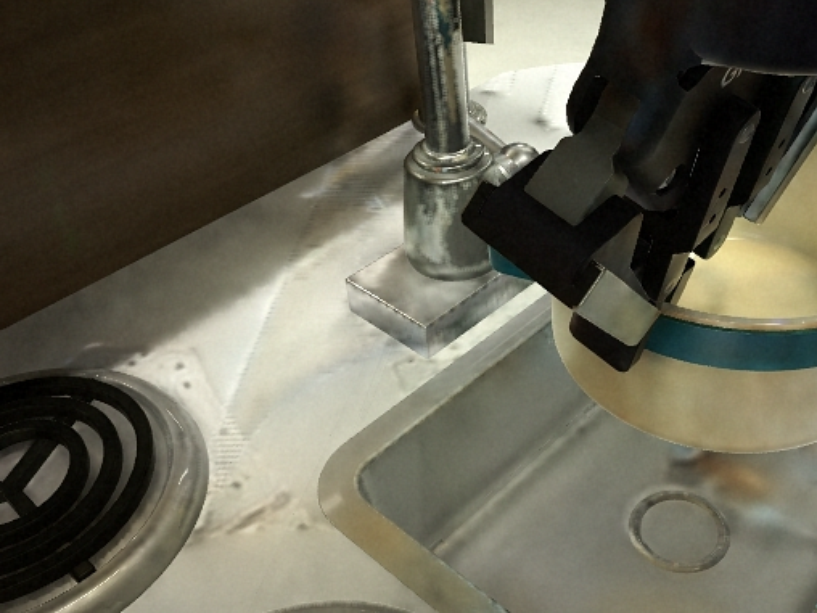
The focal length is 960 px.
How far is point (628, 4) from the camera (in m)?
0.167
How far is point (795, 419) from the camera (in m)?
0.284
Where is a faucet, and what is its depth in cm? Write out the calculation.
Location: (449, 116)
Edge pixels: (416, 62), (462, 59)
Apparent size = sqrt((462 - 416)^2 + (62 - 59)^2) = 46 px
Real size ≈ 1.8 cm
Depth = focal length * real size / apparent size = 960 * 1.8 / 46 = 37.6 cm
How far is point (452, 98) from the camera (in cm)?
38.0
